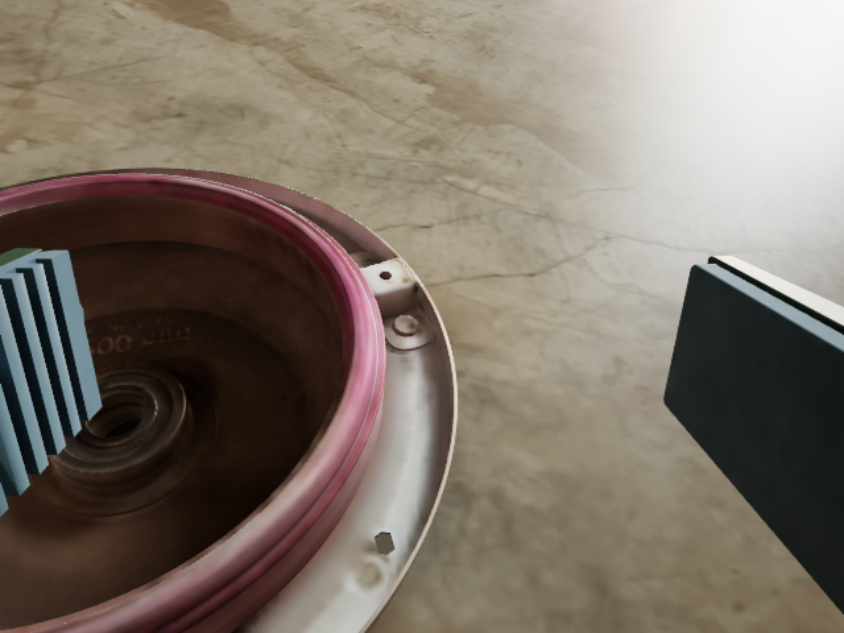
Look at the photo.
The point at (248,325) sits 13.7 cm from the gripper's fingertips.
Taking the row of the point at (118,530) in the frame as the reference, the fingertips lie above it.
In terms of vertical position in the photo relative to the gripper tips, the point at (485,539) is further down.
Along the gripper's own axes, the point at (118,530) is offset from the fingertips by 7.4 cm left, 7.7 cm down and 4.8 cm forward.
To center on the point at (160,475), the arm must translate left.
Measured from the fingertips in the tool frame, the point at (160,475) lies 6.7 cm left, 7.0 cm down and 6.2 cm forward.
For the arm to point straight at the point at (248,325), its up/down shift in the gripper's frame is 4.7 cm down.
